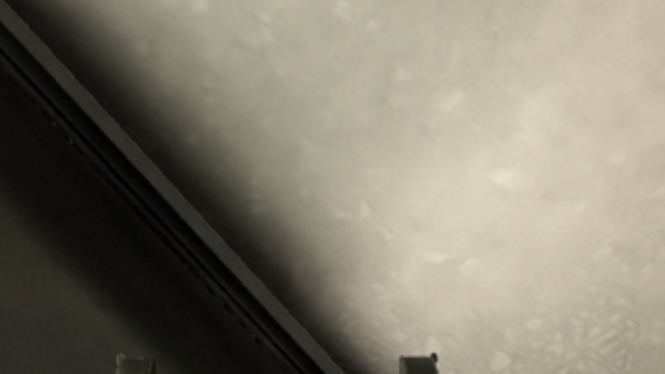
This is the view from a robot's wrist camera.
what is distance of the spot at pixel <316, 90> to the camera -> Around 8.6 in
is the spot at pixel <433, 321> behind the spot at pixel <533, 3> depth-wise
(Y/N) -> Y
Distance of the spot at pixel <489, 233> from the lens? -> Around 9.1 in
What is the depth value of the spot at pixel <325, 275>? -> Around 9.8 in
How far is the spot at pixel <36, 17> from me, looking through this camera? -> Around 8.8 in
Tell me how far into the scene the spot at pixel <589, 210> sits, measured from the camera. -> Around 8.8 in
